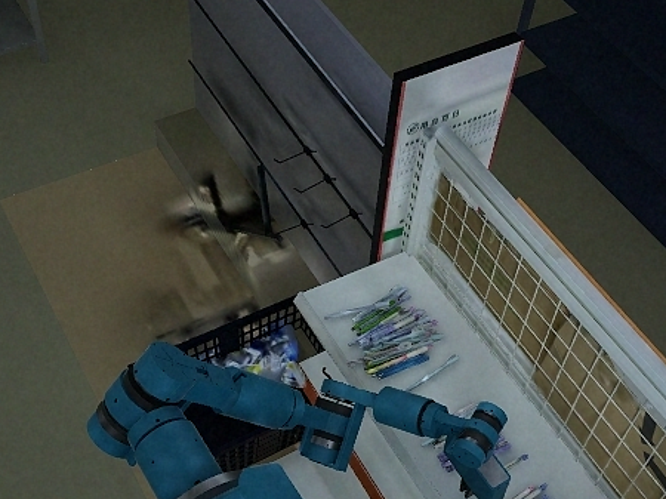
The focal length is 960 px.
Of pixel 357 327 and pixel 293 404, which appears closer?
pixel 293 404

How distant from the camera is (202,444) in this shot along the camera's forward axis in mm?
1468

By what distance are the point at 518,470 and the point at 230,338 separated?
1.17 m

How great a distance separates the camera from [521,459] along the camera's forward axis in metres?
1.91

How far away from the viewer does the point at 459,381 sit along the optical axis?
81.25 inches

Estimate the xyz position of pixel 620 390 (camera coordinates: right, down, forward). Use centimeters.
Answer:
(53.3, 26.0, 175.6)

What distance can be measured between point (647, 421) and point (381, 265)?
0.76 m

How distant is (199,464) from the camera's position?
143.0 centimetres

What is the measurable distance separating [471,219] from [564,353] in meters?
0.35

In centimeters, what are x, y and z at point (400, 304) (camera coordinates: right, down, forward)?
(15.3, 12.5, 217.7)

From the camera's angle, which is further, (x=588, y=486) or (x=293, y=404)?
(x=588, y=486)

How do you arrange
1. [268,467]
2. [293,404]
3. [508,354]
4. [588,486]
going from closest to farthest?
[268,467], [293,404], [588,486], [508,354]

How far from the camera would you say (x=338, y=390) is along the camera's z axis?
5.725ft

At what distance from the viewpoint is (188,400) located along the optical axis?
60.71 inches

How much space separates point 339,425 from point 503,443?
1.383 feet

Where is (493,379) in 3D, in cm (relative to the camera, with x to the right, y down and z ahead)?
(34.9, 28.3, 207.1)

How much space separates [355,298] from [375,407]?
1.722 ft

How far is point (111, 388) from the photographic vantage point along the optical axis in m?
1.52

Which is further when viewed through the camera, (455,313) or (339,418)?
(455,313)

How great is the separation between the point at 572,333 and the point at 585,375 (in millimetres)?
87

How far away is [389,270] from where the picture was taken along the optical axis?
224.7cm

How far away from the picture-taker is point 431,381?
2060 mm

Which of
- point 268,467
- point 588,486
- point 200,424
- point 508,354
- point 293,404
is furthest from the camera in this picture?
point 200,424
